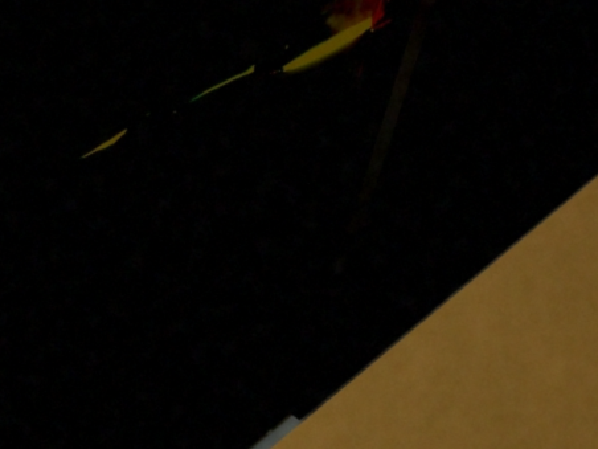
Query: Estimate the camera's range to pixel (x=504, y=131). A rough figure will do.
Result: Approximately 2.3 metres.
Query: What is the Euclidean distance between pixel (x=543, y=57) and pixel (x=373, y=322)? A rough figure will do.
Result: My estimate is 0.5 metres.
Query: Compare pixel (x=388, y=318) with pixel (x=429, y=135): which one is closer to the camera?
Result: Pixel (x=429, y=135) is nearer the lens.
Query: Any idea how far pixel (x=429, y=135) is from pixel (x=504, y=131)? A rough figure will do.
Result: The distance is about 0.3 metres.
